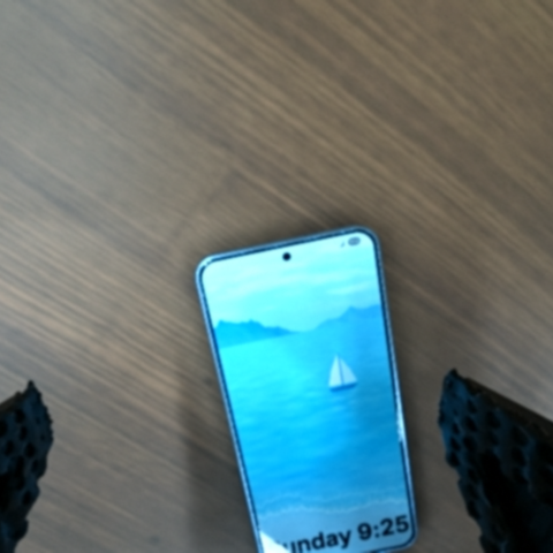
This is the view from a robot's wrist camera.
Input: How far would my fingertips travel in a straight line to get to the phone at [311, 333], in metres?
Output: About 0.072 metres from the phone at [311, 333].
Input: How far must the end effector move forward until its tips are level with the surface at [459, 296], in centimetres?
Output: Still 7.6 centimetres.
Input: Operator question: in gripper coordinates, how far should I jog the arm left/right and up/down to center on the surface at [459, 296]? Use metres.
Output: Aligning the claw with the surface at [459, 296] in the gripper's frame takes 0.092 metres to the right and 0.017 metres down.
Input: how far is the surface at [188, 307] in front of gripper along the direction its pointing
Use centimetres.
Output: 7.0 centimetres from the fingertips.
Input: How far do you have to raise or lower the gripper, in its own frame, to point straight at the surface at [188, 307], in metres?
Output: The gripper's vertical error to the surface at [188, 307], expressed in its own frame, is 0.017 metres down.
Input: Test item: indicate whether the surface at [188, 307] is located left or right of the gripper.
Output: Left, no doubt.
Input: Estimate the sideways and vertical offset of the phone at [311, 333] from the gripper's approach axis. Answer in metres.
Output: It's 0.028 metres to the right and 0.025 metres down.
